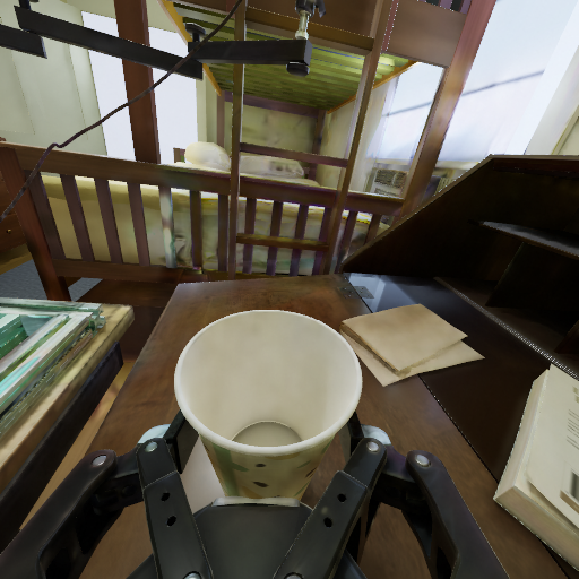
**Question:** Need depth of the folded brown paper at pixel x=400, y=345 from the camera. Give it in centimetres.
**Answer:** 31.1 cm

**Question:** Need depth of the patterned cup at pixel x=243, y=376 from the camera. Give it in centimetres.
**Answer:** 17.3 cm

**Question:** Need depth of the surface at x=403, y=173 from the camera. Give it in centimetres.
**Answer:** 111.5 cm

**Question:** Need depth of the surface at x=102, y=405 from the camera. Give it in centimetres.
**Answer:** 104.0 cm

